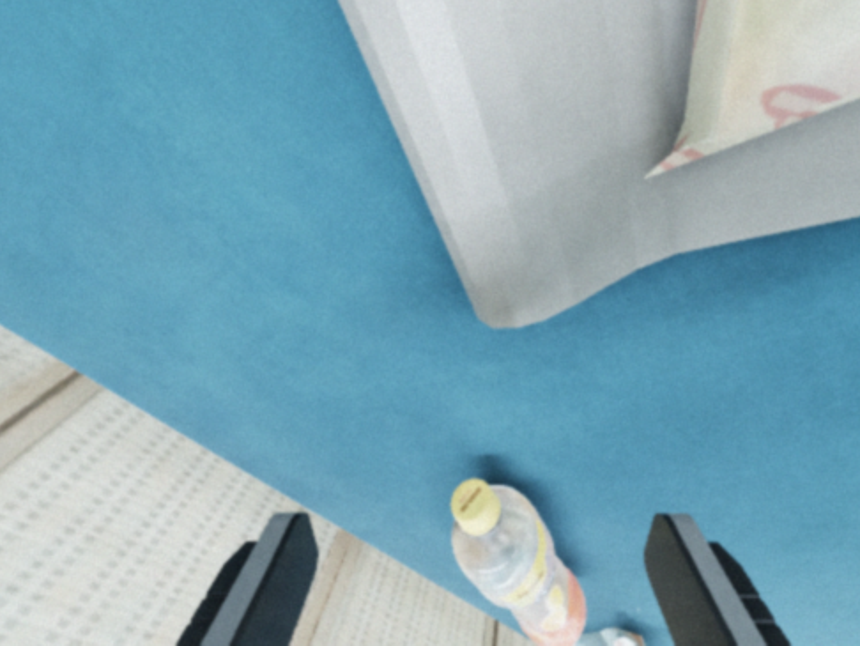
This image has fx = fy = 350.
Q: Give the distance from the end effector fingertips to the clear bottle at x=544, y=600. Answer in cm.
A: 25.7
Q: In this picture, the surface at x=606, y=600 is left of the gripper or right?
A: right
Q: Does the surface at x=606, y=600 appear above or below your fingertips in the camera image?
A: below
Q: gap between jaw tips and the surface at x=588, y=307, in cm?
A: 10.9
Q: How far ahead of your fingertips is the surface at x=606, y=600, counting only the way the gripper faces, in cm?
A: 16.8
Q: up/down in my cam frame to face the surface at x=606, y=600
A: down
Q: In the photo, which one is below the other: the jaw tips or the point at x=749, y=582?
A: the point at x=749, y=582
